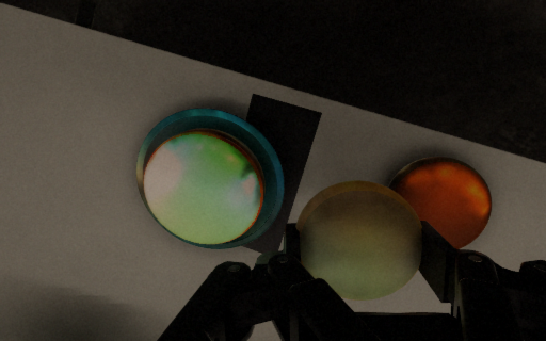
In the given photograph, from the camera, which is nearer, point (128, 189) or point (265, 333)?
point (128, 189)

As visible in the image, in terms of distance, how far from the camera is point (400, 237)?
147mm

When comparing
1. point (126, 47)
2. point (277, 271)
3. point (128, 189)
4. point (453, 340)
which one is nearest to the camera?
point (453, 340)

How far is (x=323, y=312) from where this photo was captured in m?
0.085

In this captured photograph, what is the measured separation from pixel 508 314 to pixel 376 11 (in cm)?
98.2

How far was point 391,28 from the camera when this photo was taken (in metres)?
0.907

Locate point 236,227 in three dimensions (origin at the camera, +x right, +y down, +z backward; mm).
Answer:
(-22, 35, -193)

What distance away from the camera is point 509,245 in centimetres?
21.8

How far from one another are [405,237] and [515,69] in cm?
104.5

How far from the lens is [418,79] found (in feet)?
3.067

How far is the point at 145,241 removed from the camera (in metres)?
0.236

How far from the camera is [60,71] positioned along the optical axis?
211 mm

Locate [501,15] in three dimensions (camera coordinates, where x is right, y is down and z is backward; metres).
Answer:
(0.636, -0.431, -0.881)

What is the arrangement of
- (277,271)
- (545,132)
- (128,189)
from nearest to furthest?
(277,271) → (128,189) → (545,132)

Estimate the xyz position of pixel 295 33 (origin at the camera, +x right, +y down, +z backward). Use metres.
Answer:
(0.067, -0.401, -0.928)

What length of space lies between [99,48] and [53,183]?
0.104 meters

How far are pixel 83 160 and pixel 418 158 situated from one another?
23.0cm

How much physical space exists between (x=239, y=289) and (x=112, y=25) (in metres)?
1.083

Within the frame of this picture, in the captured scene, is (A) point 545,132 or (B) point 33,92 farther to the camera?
(A) point 545,132

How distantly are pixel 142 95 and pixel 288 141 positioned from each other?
4.01 inches

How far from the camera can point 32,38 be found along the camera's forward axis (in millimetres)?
207

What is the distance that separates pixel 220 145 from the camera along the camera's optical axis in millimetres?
180

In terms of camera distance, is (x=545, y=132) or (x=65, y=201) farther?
(x=545, y=132)
